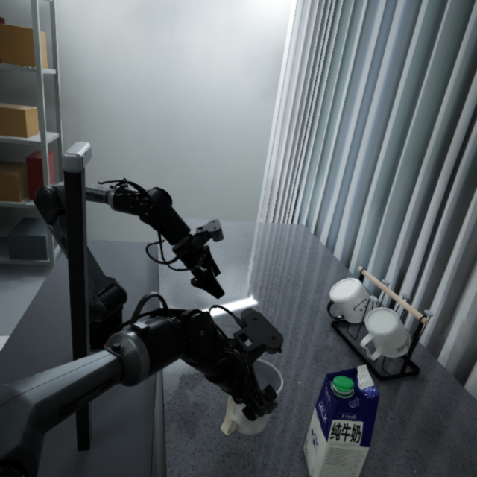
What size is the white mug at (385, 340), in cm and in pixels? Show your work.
True size ≈ 12.1 cm
Edges: (369, 312), (395, 357)
Size in the image = √((395 − 369)² + (357 − 312)²) = 52 px
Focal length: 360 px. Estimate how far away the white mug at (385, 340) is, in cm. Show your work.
Depth = focal length × true size ÷ size in the image = 360 × 12.1 ÷ 52 = 83.8 cm
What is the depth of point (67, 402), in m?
0.294
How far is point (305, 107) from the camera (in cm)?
193.1
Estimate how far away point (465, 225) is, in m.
0.921
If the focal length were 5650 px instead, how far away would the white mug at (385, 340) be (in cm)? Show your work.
Depth = focal length × true size ÷ size in the image = 5650 × 12.1 ÷ 52 = 1314.7 cm
